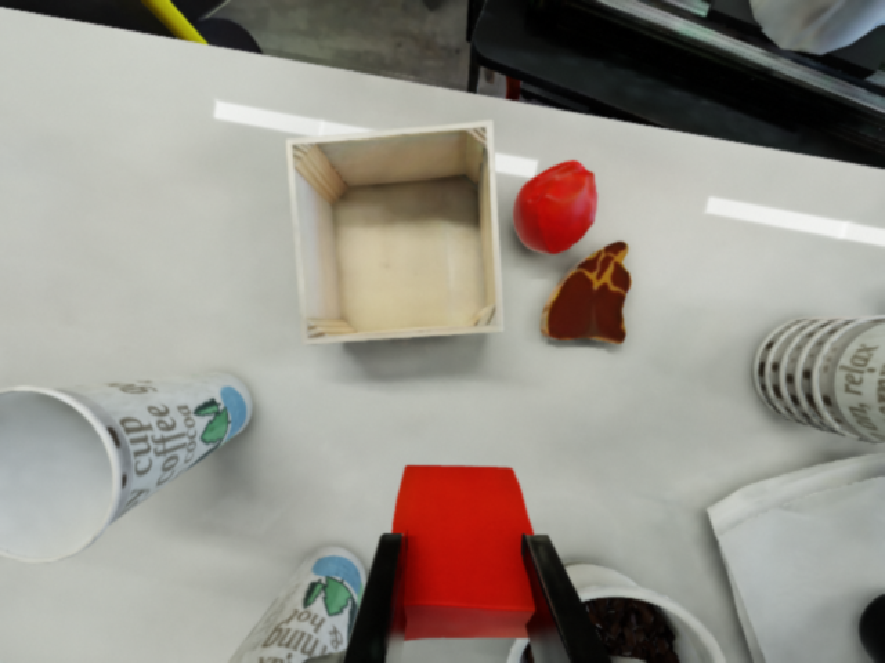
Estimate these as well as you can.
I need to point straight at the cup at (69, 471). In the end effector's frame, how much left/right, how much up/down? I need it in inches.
left by 9 inches, down by 1 inch

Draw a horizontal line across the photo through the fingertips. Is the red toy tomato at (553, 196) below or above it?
above

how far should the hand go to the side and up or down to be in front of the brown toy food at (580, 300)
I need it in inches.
right by 4 inches, up by 3 inches

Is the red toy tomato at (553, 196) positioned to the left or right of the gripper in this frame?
right

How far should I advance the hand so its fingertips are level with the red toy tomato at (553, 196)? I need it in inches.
5 inches

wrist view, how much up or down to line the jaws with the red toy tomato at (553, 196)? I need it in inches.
up by 6 inches

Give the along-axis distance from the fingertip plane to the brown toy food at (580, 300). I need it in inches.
6 inches

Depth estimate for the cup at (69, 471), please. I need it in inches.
7 inches

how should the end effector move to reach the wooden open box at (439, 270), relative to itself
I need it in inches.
left by 0 inches, up by 4 inches, forward by 7 inches

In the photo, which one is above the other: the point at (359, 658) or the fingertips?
the fingertips

